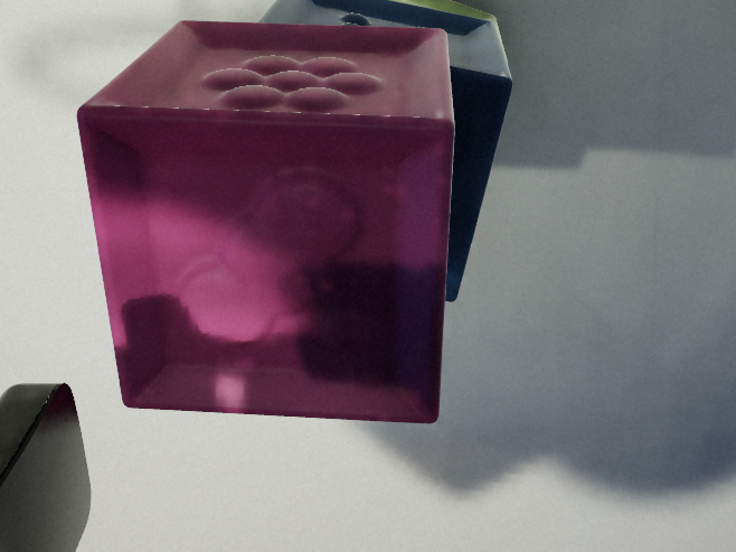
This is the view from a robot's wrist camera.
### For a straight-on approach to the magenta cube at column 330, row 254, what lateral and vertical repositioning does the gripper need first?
It needs 1.2 cm left and 1.2 cm up.

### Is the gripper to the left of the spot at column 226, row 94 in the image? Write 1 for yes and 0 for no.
0

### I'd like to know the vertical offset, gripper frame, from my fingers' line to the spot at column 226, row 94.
3.2 cm up.

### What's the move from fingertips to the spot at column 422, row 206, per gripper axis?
Head 0.2 cm right, 2.1 cm up and 1.3 cm forward.

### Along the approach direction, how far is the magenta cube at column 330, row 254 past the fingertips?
1.5 cm forward.

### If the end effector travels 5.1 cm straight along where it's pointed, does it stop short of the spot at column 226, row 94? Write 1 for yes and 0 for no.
0

